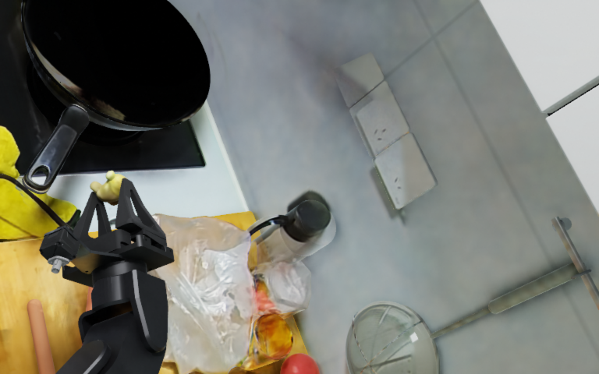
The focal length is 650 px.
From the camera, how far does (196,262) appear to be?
979 millimetres

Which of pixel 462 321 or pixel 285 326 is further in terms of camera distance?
pixel 285 326

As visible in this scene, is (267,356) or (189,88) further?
(189,88)

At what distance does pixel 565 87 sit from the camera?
42.2 centimetres

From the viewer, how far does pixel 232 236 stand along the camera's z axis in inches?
40.91

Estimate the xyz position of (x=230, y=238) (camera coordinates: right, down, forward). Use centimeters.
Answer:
(-11.0, 8.3, 103.3)

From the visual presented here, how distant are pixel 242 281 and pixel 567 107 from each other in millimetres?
652

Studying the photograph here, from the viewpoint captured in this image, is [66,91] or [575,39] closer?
[575,39]

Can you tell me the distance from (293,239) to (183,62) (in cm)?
38.1

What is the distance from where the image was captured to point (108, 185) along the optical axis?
2.383 feet

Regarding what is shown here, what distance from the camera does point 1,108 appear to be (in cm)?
100.6

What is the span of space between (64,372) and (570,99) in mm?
478

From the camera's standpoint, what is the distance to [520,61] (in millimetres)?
442

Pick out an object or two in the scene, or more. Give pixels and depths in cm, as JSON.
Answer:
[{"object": "pink sausage", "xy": [38, 326], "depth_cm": 84.8}, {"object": "black pan", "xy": [88, 65], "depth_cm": 108.7}, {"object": "jug", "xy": [269, 241], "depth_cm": 106.9}, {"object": "strainer", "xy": [387, 329], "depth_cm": 95.8}]

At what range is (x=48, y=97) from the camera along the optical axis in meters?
1.064

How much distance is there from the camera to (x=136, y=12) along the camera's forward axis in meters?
1.144

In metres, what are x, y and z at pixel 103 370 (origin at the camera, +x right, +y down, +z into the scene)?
(-0.176, 0.164, 0.580)

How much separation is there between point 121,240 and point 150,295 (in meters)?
0.064
